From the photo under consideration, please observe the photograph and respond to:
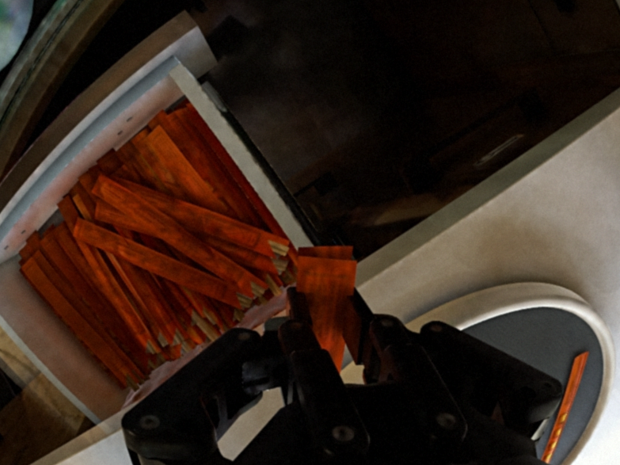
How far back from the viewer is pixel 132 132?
1.185 ft

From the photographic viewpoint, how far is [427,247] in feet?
0.90

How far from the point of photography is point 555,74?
0.46 meters

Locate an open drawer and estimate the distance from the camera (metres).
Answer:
[101,123], 0.278 metres

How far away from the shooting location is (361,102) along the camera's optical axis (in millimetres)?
1073

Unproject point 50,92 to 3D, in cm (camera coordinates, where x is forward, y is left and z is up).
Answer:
(32.4, 29.1, 17.7)

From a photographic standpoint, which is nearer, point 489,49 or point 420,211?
point 420,211

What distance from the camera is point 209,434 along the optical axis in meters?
0.07

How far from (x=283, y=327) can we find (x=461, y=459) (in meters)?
0.07

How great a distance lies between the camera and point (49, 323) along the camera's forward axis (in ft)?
1.21

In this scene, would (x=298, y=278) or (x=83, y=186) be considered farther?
(x=83, y=186)

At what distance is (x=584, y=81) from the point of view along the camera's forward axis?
0.38m

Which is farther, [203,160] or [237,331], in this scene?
[203,160]

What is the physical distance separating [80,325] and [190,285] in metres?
0.17

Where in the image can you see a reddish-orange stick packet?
(194,279)

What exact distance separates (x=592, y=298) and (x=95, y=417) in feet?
2.00

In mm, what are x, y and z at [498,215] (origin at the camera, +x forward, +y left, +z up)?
(275, -157, 19)

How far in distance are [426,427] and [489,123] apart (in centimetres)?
47.9

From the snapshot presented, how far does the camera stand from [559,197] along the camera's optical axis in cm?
27.9
